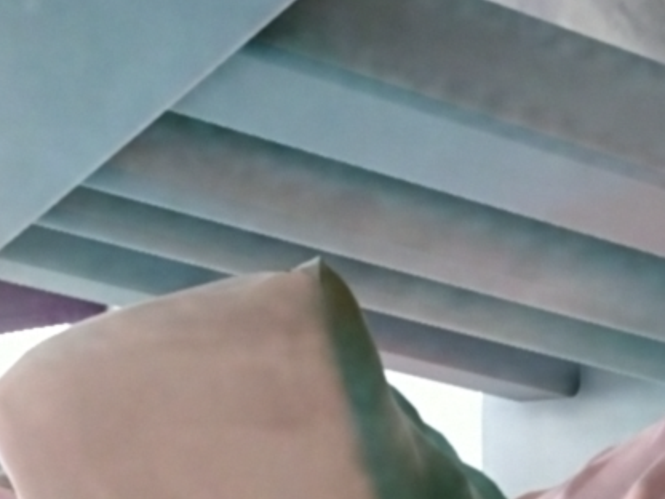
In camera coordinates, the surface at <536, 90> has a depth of 204 mm.
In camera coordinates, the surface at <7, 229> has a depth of 313 mm.
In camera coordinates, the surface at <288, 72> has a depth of 196 mm.
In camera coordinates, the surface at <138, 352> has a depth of 119 mm.
